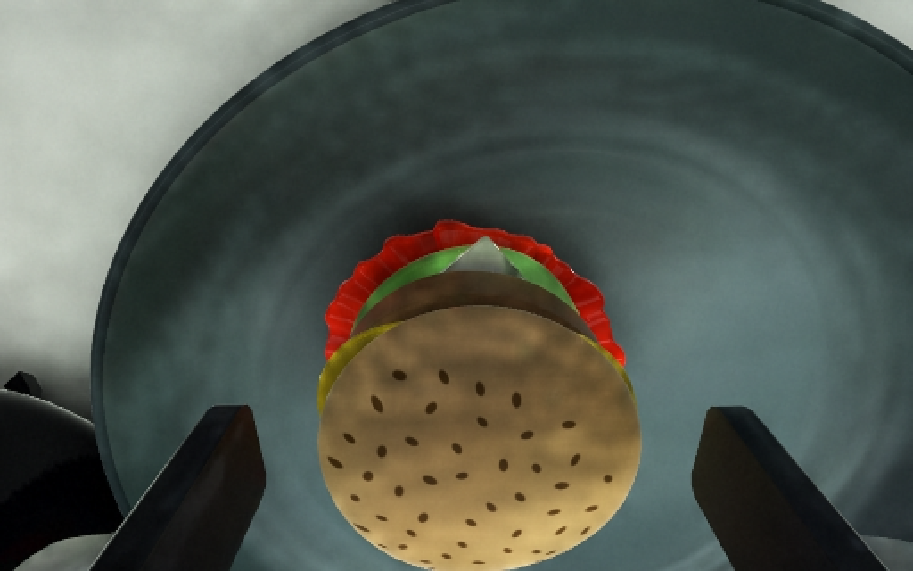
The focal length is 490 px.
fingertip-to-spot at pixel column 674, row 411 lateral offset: 6.8 centimetres to the right
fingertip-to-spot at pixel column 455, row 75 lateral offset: 0.4 centimetres to the left
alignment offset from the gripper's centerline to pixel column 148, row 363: 9.0 centimetres to the left, 1.0 centimetres down
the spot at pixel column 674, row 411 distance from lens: 16.2 centimetres
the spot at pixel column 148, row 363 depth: 13.9 centimetres
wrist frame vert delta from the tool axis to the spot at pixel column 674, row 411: 3.7 centimetres down
